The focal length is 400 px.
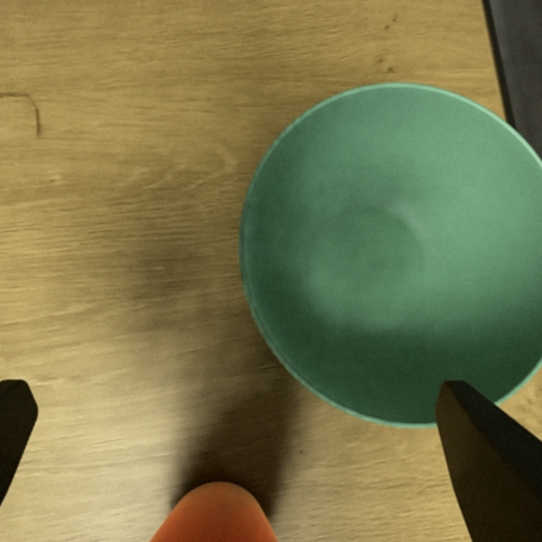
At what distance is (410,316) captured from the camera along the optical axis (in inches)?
8.92

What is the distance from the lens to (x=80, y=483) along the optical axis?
20.6 centimetres

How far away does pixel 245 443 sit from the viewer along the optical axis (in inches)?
8.47

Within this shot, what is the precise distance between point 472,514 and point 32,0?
315 millimetres

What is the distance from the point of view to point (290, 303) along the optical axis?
0.215 m

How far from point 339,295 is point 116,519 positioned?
16.7 cm

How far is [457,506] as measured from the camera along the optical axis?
220 millimetres

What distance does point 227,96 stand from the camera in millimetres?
242

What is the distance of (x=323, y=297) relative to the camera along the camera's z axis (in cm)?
22.5

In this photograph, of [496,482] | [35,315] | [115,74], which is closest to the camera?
[496,482]

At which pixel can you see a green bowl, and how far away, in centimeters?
(351, 300), 22.6 centimeters

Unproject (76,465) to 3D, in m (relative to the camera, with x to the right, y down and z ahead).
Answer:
(-0.101, 0.101, 0.207)

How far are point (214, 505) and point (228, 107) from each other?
0.690 feet

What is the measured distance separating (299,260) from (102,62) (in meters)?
0.162

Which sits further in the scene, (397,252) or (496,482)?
(397,252)

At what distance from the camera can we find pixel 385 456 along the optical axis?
0.221m

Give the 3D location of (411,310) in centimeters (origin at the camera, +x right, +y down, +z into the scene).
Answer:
(8.2, 2.3, 22.7)

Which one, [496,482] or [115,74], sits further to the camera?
[115,74]
